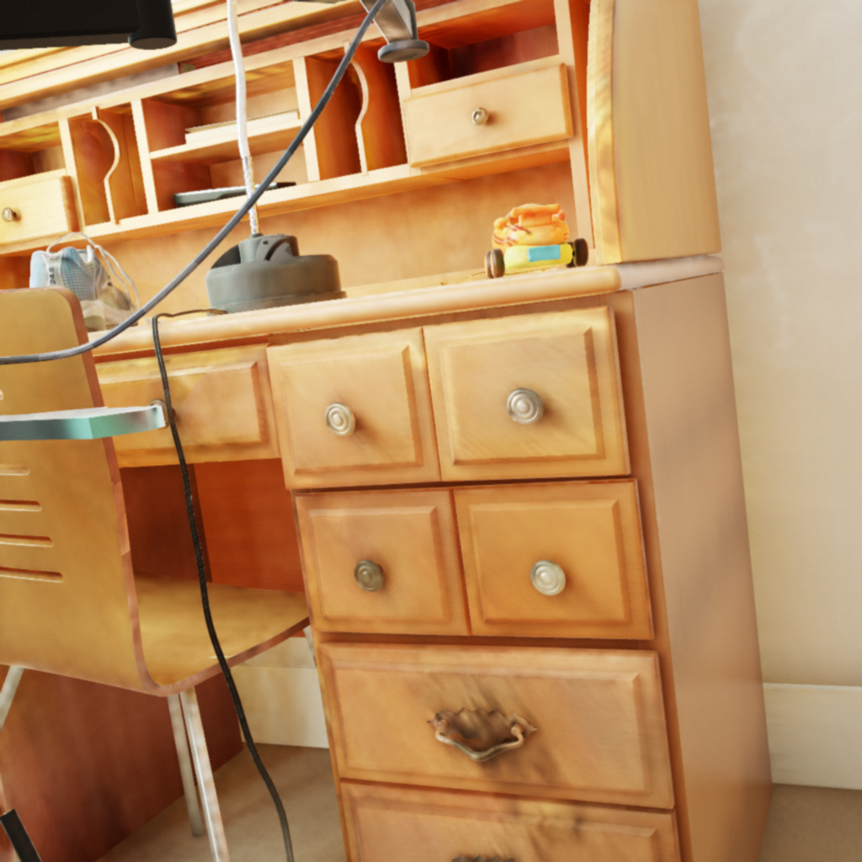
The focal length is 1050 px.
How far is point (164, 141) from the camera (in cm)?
151.4
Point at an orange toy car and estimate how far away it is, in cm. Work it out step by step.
Location: (527, 231)
Opposite edges: (529, 203), (538, 270)
Apparent size = sqrt((538 - 529)**2 + (270 - 203)**2) = 68 px
Physical size ~ 6.6 cm
Depth = focal length * physical size / apparent size = 1050 * 6.6 / 68 = 101.9 cm
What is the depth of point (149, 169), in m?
1.488
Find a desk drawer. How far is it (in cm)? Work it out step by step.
Location: (461, 396)
Opposite edges: (439, 324), (456, 480)
Apparent size = sqrt((456 - 439)**2 + (480 - 324)**2) = 157 px
Physical size ~ 14.3 cm
Depth = focal length * physical size / apparent size = 1050 * 14.3 / 157 = 95.6 cm
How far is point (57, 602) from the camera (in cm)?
104.1
